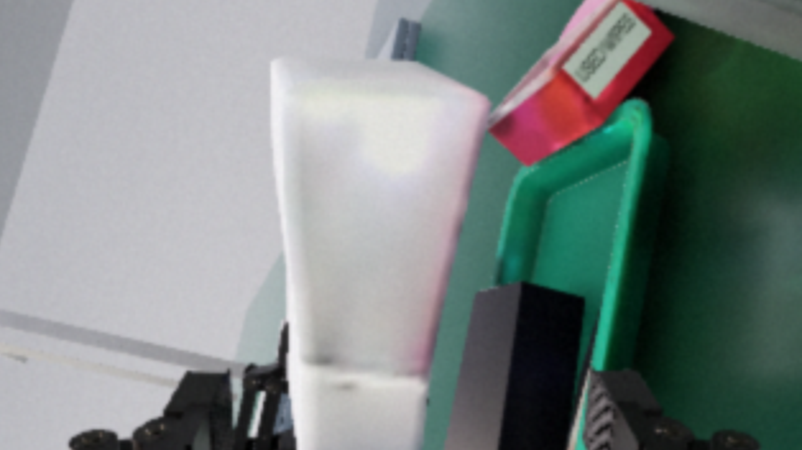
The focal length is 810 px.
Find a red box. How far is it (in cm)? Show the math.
Position in the image: (547, 108)
Endpoints: (511, 151), (651, 11)
Span in the image = √((651 - 511)² + (151 - 11)²) = 198 px
Real span ≈ 13.2 cm
Distance from the camera = focal length · real span / span in the image = 810 · 13.2 / 198 = 54.0 cm
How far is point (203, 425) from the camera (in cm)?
14.0
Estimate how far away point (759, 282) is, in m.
0.37
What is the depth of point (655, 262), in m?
0.46
